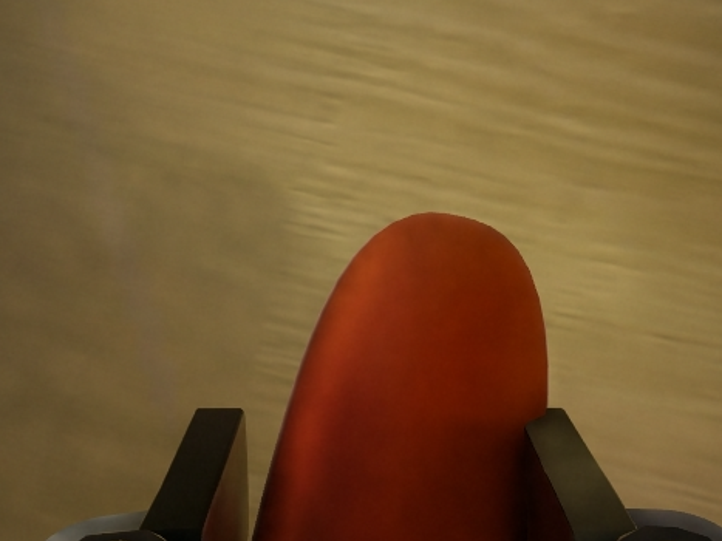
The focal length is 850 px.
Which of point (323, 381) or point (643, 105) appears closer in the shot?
point (323, 381)

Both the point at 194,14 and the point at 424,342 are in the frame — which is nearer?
the point at 424,342

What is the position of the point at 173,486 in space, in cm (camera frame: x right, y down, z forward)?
(-2.3, 2.6, 10.3)

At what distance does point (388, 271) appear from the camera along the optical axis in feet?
0.412

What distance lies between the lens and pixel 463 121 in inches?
9.11

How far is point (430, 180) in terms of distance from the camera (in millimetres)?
226

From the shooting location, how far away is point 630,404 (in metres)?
0.212

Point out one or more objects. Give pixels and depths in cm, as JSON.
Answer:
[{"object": "reddish-orange oval capsule", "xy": [401, 350], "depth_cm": 12.1}]

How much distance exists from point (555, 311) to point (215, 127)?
0.102 metres

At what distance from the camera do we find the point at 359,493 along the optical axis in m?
0.115

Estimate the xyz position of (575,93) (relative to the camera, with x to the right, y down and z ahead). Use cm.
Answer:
(6.0, -4.9, 23.5)

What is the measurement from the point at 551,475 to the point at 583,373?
0.113 metres

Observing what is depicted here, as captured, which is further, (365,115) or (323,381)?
(365,115)

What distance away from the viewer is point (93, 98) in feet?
0.749

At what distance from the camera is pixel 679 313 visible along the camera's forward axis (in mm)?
219

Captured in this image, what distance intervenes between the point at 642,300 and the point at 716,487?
49 millimetres

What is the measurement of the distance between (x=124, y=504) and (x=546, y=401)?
11.7cm

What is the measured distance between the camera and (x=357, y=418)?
11.9cm
